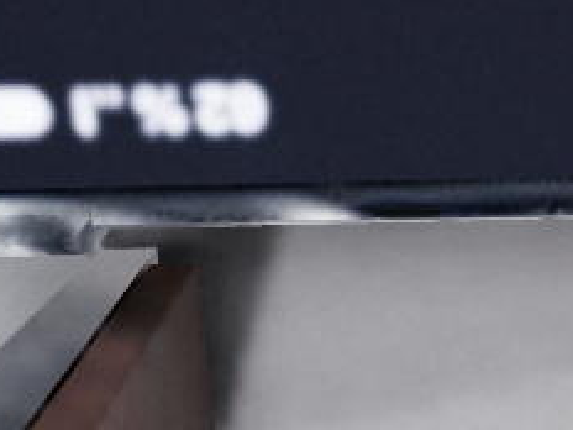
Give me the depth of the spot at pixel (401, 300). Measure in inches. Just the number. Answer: 3.3
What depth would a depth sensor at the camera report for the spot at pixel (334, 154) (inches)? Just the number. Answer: 2.6
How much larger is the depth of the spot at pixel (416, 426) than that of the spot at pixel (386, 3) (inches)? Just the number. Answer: 0.9
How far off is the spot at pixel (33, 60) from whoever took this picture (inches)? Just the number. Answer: 2.7
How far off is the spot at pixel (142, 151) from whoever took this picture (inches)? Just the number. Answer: 2.7
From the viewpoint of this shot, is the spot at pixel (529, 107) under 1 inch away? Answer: no
